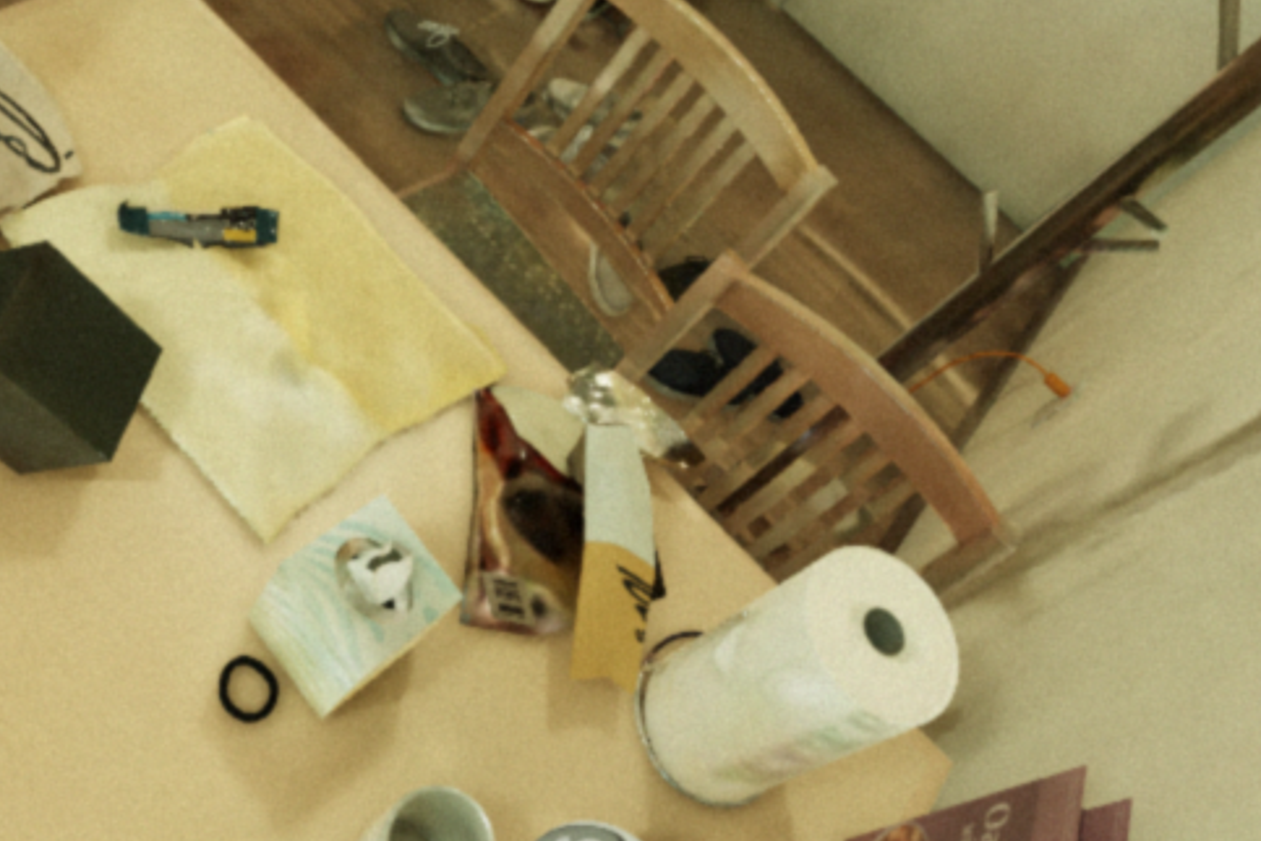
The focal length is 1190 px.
- the paper towel roll at (828, 659) span across: 14.4 cm.
